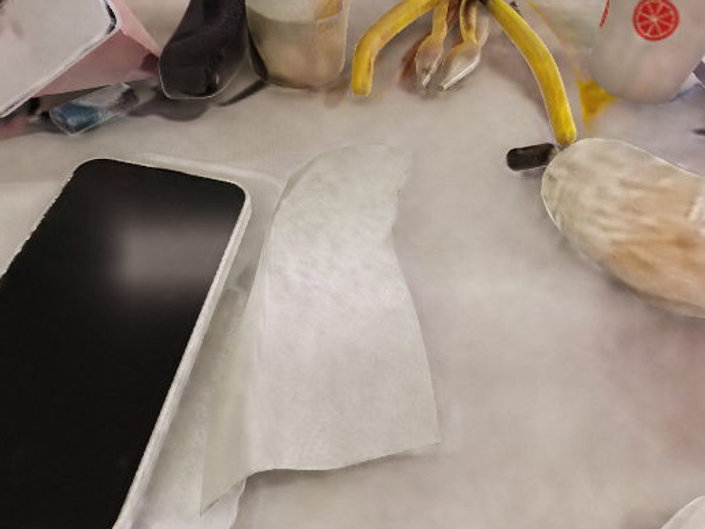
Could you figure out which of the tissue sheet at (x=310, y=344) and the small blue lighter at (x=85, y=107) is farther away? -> small blue lighter
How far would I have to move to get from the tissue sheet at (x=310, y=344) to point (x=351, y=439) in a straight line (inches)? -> 1.3
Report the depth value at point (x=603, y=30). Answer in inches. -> 13.0
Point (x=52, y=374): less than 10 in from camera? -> Yes
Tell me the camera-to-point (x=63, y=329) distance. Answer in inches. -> 8.1
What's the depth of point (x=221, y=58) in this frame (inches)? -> 11.3
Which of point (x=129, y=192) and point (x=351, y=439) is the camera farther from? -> point (x=129, y=192)
